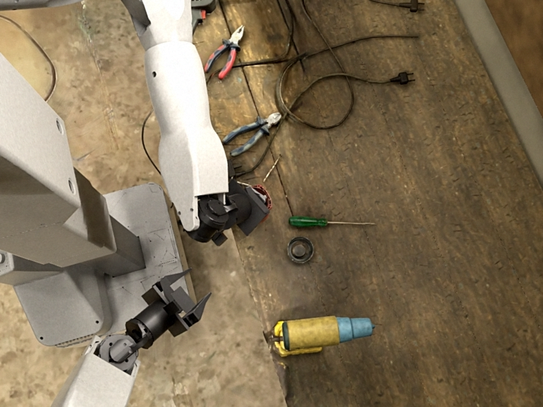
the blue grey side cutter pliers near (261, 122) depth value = 1.27 meters
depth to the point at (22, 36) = 2.32 meters
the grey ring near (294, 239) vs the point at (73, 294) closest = the grey ring near (294, 239)
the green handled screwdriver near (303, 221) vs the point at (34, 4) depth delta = 0.38 meters
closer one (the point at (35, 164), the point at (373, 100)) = the point at (35, 164)
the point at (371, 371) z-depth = 1.14 meters
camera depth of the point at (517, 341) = 1.16 meters
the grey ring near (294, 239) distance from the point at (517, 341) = 0.56 meters
